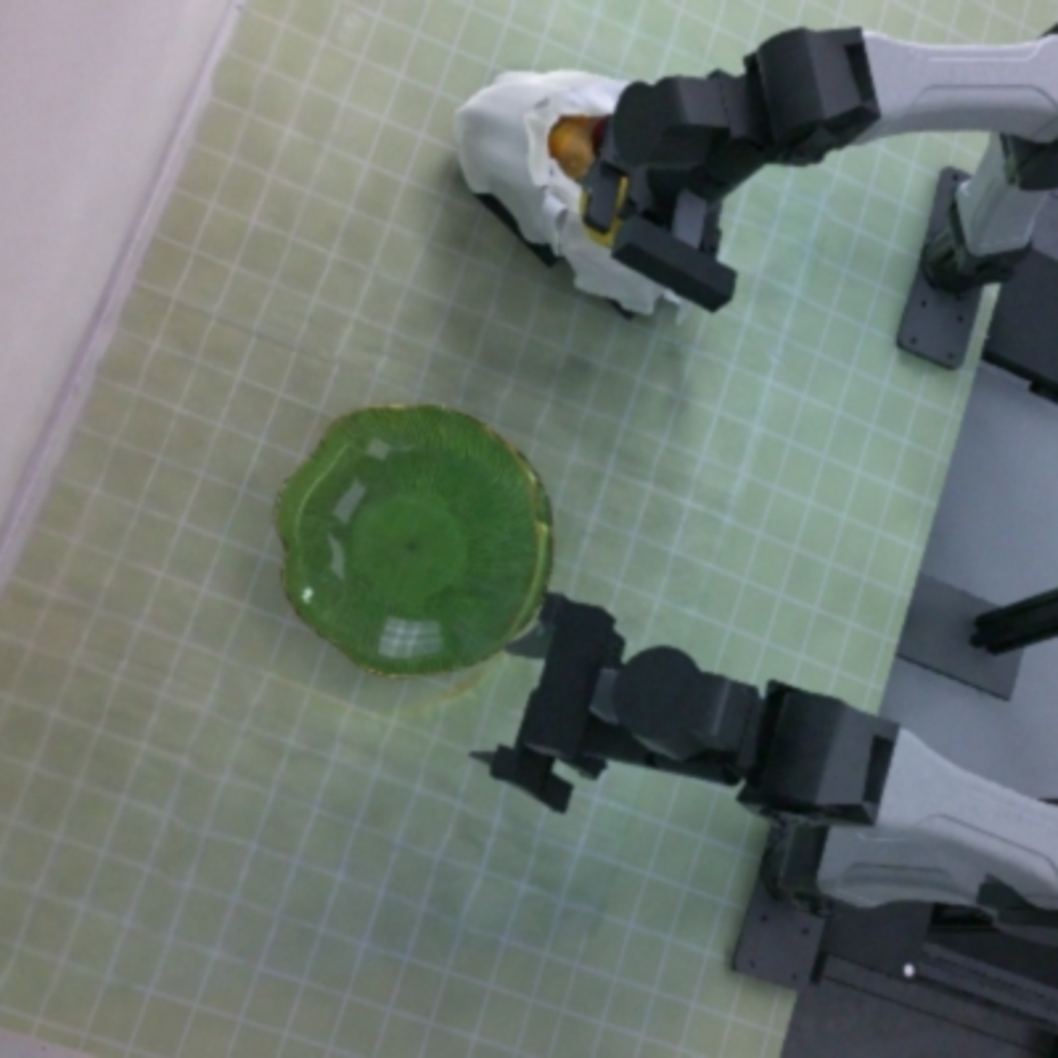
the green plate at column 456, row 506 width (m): 0.22
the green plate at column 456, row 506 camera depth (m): 1.57
